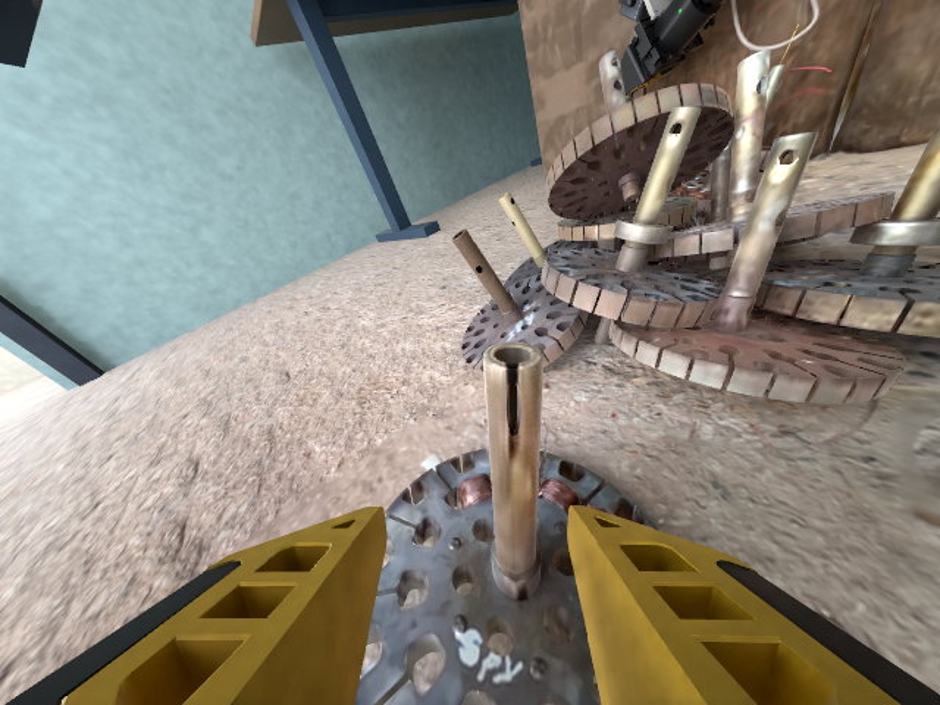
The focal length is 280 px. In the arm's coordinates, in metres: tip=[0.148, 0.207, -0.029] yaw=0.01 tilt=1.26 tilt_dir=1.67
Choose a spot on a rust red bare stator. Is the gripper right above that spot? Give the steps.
Rust red bare stator: at (787, 347)
Going straight down, the gripper lands at: (508, 566)
Gap right in the picture ≈ 0.165 m
Gap up in the picture ≈ 0.091 m
Picture right, in the arm's axes = (cos(yaw), sin(yaw)) = (cos(0.01), sin(0.01)) = (1.000, 0.010)
Picture up, in the arm's axes = (-sin(yaw), cos(yaw)) = (-0.010, 1.000)
Move = gap right × picture right + gap up × picture up = 0.165 × (1.000, 0.010) + 0.091 × (-0.010, 1.000) = (0.164, 0.093) m
Goal = tip + move = (0.148, 0.207) + (0.164, 0.093) = (0.312, 0.300) m
Distance to move = √(0.164² + 0.093²) = 0.189 m
Lined up (within 0.02 m)? 0.189 ≥ 0.02, so no
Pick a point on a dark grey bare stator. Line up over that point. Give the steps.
Dark grey bare stator: at (636, 281)
Going straight down, the gripper lands at: (508, 566)
Gap right in the picture ≈ 0.116 m
Gap up in the picture ≈ 0.159 m
Picture right, in the arm's axes = (cos(yaw), sin(yaw)) = (cos(0.01), sin(0.01)) = (1.000, 0.010)
Picture up, in the arm's axes = (-sin(yaw), cos(yaw)) = (-0.010, 1.000)
Move = gap right × picture right + gap up × picture up = 0.116 × (1.000, 0.010) + 0.159 × (-0.010, 1.000) = (0.114, 0.160) m
Goal = tip + move = (0.148, 0.207) + (0.114, 0.160) = (0.262, 0.367) m
Distance to move = √(0.114² + 0.160²) = 0.196 m
Lined up before moving (within 0.02 m)? 0.196 ≥ 0.02, so no
